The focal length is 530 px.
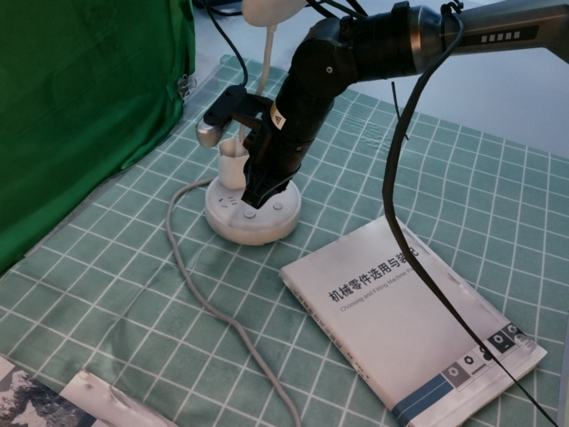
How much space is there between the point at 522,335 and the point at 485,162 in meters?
0.35

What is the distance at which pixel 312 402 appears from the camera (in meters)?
0.56

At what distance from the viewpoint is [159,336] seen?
60.0 cm

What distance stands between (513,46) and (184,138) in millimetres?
557

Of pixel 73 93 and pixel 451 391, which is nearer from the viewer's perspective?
pixel 451 391

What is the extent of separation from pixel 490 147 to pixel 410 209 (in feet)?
0.77

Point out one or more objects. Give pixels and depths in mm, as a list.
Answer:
- power cord [199,295]: 638 mm

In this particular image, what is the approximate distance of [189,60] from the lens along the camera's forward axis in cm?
90.2

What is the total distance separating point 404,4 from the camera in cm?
44.9

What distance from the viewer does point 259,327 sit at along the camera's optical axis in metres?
0.62

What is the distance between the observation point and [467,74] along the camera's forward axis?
1086mm

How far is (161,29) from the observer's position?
31.43 inches

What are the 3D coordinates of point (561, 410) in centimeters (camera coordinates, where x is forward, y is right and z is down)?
(57.6, 30.1, 21.4)

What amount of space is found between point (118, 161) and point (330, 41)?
43.8cm

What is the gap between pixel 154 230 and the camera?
715mm

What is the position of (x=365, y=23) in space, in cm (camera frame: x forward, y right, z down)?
(46.4, 7.1, -16.6)

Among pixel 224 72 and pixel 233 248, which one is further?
pixel 224 72

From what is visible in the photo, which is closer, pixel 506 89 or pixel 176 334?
pixel 176 334
